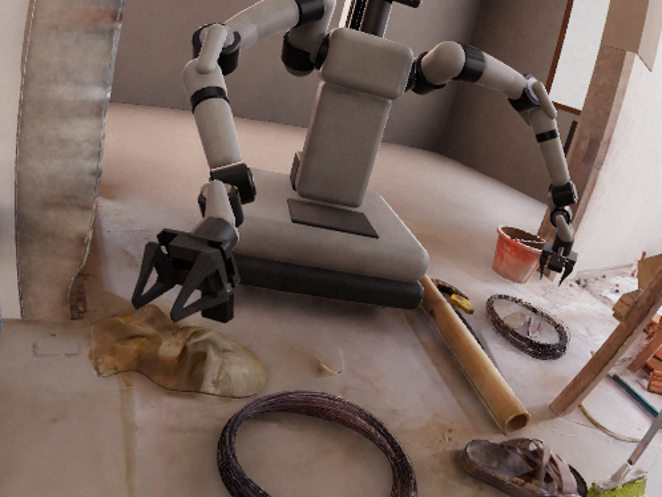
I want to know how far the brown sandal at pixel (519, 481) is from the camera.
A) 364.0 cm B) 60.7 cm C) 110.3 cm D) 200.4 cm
B)
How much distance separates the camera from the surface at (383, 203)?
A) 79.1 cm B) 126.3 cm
B)
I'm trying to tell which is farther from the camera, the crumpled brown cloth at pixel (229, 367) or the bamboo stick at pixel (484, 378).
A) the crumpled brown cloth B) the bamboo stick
B)
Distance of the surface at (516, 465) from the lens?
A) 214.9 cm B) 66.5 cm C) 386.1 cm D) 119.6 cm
B)
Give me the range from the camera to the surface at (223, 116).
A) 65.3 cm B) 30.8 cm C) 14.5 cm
A)
